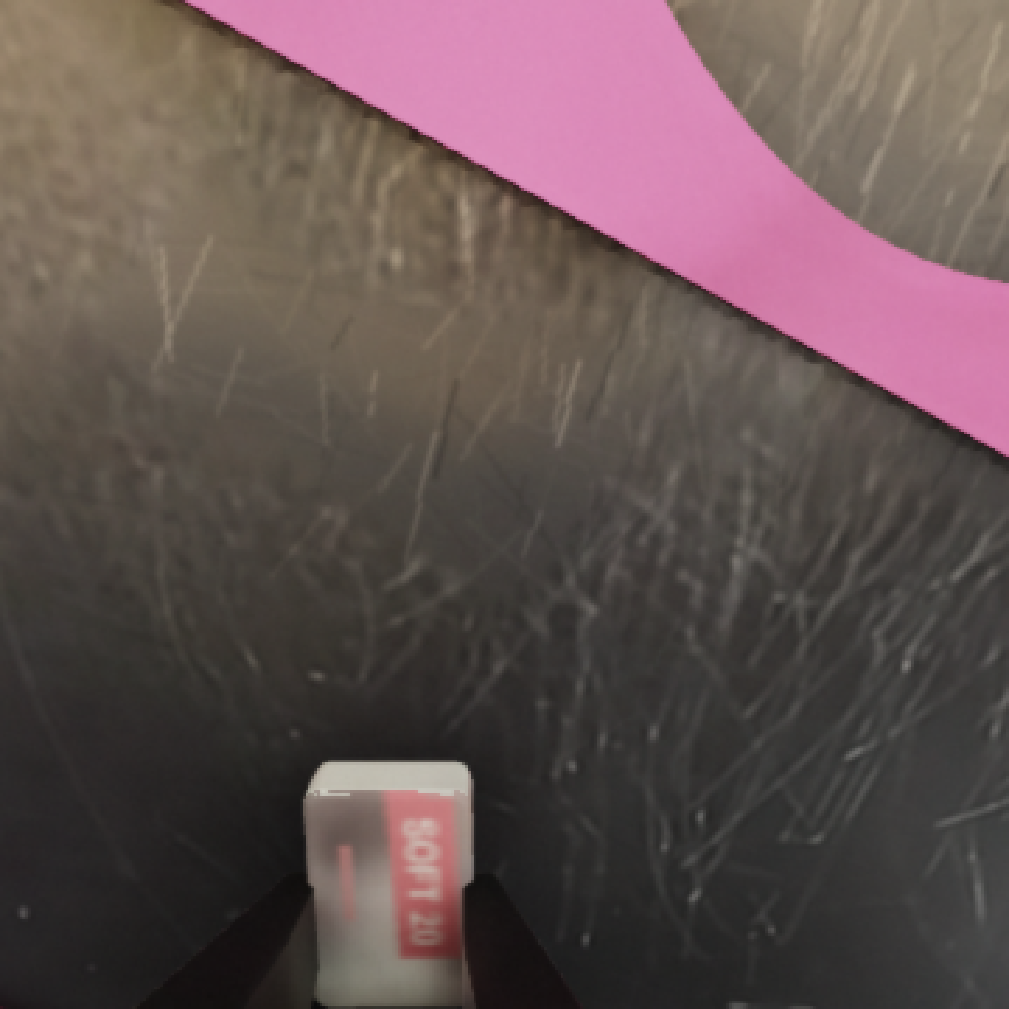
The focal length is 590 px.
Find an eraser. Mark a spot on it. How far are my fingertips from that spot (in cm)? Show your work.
Where the fingertips would meet: pixel (384, 907), depth ≈ 7.8 cm
Eraser: pixel (407, 915), depth ≈ 7.3 cm
Ahead = object depth - fingertip depth = 7.3 - 7.8 = -0.5 cm
Right of the fingertips ≈ 0.4 cm
Down from the fingertips ≈ -0.2 cm
Total distance = sqrt(ahead^2 + right^2 + down^2) = sqrt((-0.5)^2 + 0.4^2 + (-0.2)^2) = 0.7 cm
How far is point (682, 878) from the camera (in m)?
0.098
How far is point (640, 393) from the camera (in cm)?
8.1
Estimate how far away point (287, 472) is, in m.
0.084
